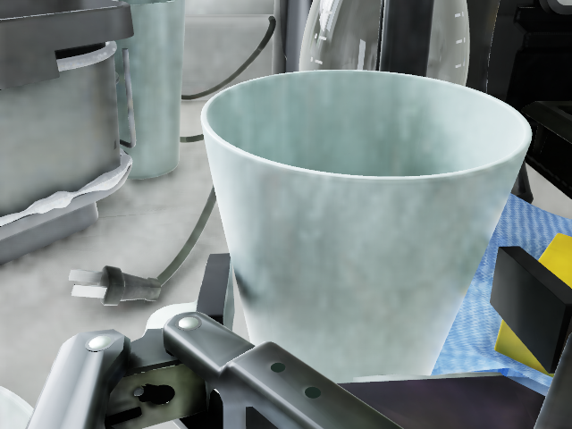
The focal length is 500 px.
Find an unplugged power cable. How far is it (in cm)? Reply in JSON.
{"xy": [147, 289], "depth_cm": 25.4}
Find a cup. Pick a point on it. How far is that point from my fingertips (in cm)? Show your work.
Where the fingertips would meet: pixel (356, 258), depth ≈ 17.3 cm
Cup: pixel (337, 201), depth ≈ 10.5 cm
Ahead = object depth - fingertip depth = 10.5 - 17.3 = -6.8 cm
Right of the fingertips ≈ -1.4 cm
Down from the fingertips ≈ -1.8 cm
Distance = √(ahead² + right² + down²) = √((-6.8)² + (-1.4)² + (-1.8)²) = 7.2 cm
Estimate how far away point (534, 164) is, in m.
0.433
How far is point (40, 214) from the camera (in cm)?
26.5
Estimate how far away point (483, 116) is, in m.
0.153
